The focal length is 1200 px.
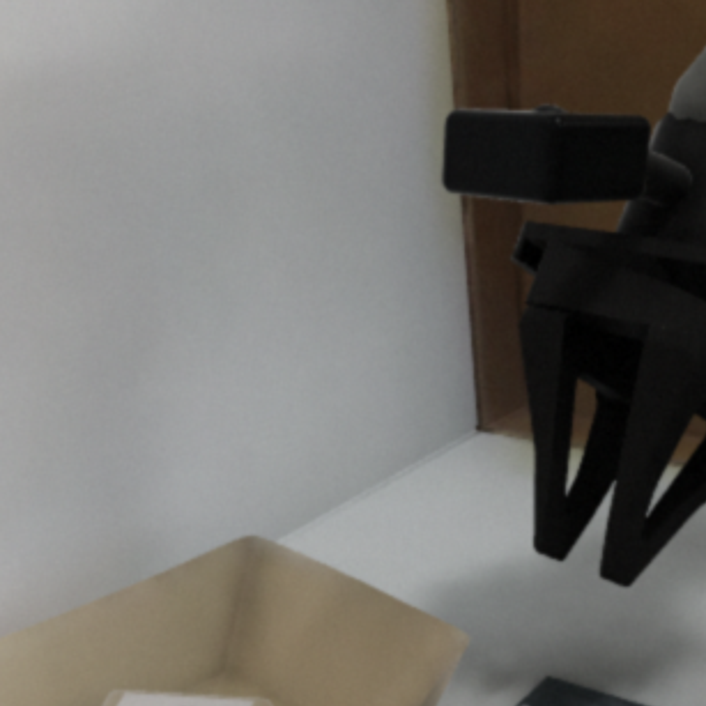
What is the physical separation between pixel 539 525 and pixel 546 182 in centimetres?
12.6

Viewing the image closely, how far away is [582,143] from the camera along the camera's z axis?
30.9cm

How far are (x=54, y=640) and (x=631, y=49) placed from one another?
41.8cm

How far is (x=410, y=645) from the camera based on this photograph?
0.387 metres

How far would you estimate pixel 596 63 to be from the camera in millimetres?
642

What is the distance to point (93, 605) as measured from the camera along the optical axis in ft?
1.386

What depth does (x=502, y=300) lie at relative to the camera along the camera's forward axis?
687 mm

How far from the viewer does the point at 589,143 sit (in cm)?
31.1

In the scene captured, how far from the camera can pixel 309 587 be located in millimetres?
435

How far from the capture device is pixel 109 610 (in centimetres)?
42.5

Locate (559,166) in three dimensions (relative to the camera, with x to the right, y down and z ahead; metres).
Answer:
(0.052, -0.047, 0.305)

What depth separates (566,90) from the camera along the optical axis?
0.657m

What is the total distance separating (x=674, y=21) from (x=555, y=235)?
10.66 inches

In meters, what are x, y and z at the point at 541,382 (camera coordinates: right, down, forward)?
(0.060, 0.010, 0.382)

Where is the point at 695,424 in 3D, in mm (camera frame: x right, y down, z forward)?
(188, 39, 656)

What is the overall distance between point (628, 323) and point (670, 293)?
1.5cm
